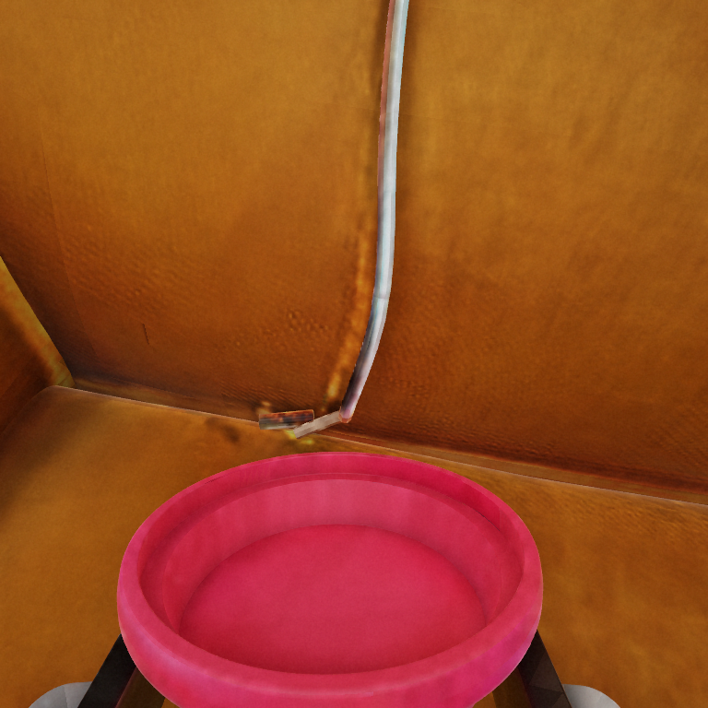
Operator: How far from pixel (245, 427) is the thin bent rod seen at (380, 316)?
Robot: 9.3 cm
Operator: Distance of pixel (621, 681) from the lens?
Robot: 13.8 cm or so.
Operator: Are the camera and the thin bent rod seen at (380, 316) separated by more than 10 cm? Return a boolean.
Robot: True
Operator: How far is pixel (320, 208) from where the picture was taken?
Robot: Looks like 14.6 cm.
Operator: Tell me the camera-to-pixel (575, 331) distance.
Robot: Roughly 15.5 cm.
